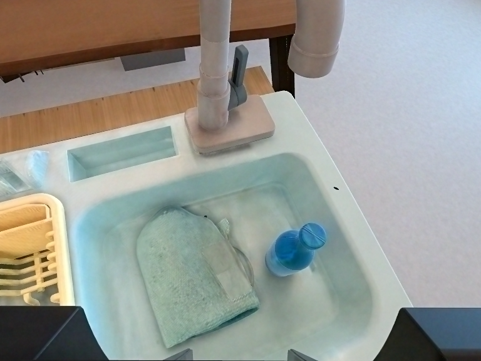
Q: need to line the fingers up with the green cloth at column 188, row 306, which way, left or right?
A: left
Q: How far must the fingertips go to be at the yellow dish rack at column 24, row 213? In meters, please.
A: roughly 0.19 meters
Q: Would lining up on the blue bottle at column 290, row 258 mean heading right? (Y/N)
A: Y
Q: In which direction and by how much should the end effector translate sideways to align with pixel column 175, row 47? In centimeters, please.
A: left: 7 centimeters
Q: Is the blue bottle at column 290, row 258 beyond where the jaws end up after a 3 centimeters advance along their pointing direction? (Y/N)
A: Y
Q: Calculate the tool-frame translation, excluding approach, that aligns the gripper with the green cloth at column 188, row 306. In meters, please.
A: left: 0.04 meters, down: 0.04 meters
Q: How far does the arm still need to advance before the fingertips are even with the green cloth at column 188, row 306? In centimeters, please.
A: roughly 8 centimeters
